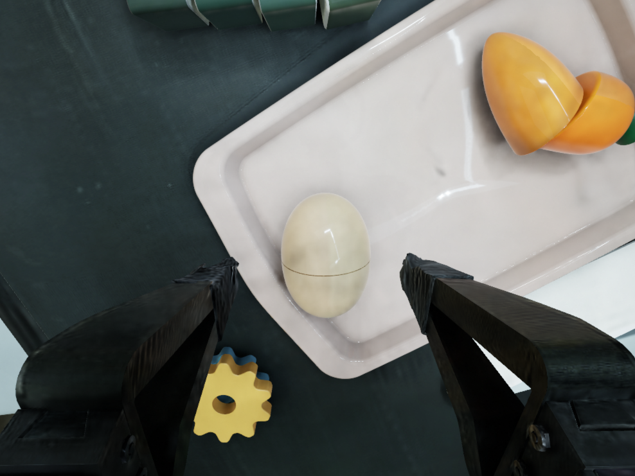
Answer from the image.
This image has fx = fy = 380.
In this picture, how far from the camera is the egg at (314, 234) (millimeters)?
161mm
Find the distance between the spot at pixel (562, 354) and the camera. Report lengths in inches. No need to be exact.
3in
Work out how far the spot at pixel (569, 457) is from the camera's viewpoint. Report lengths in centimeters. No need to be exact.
7cm
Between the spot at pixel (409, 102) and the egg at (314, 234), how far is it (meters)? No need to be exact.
0.08m
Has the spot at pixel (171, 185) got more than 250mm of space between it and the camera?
nope
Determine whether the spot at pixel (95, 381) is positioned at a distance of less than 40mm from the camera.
nope
